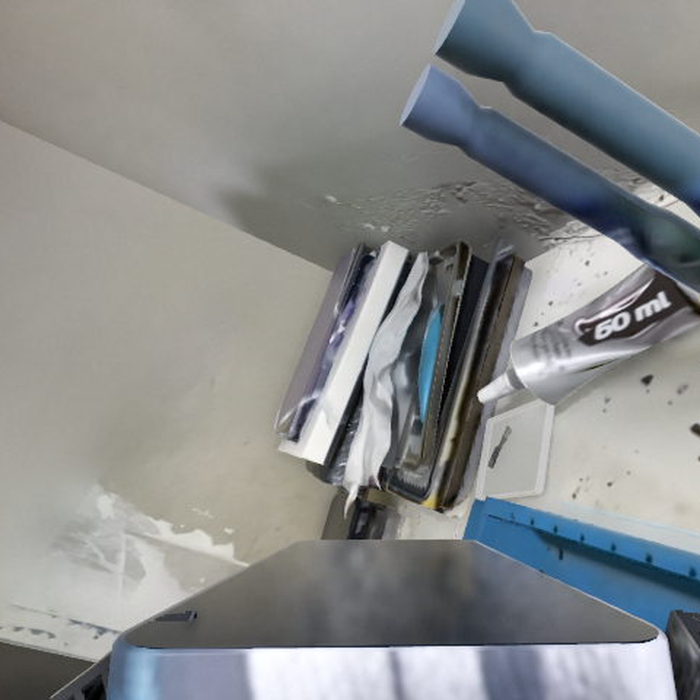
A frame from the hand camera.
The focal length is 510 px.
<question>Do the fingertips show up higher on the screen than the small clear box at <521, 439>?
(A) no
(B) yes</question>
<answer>A</answer>
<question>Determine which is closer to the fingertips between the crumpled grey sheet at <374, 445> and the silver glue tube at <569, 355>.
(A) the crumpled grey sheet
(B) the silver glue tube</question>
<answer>B</answer>
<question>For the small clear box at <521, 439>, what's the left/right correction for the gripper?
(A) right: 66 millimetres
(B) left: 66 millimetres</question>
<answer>A</answer>
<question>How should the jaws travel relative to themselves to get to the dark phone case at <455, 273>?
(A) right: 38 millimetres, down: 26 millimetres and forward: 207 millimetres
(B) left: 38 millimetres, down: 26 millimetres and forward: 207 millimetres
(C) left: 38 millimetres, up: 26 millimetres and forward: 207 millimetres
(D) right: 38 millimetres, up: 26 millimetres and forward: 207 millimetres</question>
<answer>D</answer>
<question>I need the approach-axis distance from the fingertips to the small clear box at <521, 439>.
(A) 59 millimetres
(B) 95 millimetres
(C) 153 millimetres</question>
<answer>C</answer>
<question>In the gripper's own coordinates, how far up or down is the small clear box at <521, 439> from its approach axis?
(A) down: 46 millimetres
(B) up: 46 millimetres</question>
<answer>A</answer>
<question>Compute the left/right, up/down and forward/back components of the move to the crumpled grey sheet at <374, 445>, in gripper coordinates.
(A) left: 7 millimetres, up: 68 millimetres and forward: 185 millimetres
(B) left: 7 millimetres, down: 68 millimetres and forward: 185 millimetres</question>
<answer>B</answer>
